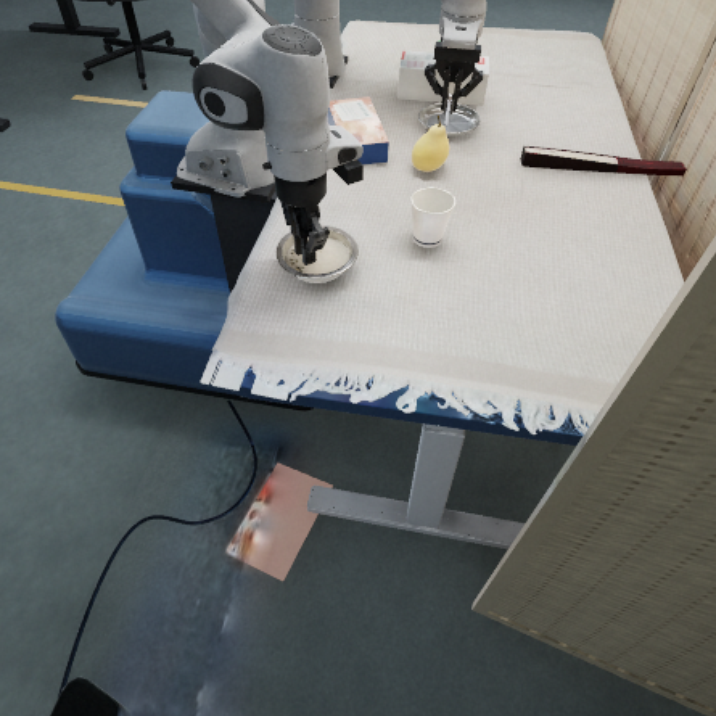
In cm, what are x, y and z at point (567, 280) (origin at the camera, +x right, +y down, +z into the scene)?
(34.6, -13.0, 95.2)

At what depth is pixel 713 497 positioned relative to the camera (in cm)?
70.6

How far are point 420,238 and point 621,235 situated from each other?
36.8 centimetres

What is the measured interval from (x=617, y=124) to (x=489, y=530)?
39.30 inches

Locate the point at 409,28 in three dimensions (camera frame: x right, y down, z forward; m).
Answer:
(0.155, -0.994, 1.640)

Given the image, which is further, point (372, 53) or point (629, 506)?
point (372, 53)

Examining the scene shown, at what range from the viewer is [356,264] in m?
0.968

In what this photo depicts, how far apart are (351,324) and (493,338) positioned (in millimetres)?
215

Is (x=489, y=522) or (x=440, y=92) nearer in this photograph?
(x=440, y=92)

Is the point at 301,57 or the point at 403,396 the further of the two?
the point at 403,396

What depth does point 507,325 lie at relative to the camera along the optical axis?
886 mm

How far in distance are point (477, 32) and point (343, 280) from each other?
56.9 centimetres

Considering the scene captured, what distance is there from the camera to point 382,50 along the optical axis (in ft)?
5.032

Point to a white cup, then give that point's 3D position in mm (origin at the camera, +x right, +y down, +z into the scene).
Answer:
(433,224), at (126, -226, 948)

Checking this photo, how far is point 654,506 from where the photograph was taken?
0.754 m

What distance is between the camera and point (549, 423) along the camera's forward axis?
0.777 m

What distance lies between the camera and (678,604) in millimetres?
957

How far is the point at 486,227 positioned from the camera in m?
1.038

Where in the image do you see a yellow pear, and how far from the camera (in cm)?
(428,144), 109.2 cm
